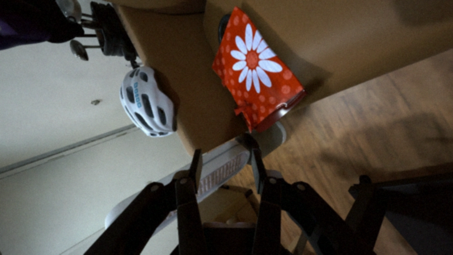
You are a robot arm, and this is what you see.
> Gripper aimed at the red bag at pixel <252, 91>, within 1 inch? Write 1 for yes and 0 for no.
0
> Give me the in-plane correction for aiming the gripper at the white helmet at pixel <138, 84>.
Translate 9.9 inches left and 0.5 inches up.
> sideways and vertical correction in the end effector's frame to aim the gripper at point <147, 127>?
The alignment correction needed for point <147, 127> in the gripper frame is 9.5 inches left and 4.3 inches down.
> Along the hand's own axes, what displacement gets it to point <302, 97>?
About 6.3 inches right, 0.4 inches up and 7.4 inches forward.
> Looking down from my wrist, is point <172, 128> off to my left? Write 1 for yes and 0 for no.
1
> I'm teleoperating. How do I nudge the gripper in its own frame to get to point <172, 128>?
Using the gripper's own axes, the move from the fingertips to point <172, 128> is 7.1 inches left, 5.2 inches down and 12.2 inches forward.
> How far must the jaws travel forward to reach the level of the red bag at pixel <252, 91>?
11.4 inches.
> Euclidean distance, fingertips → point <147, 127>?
It measures 15.1 inches.
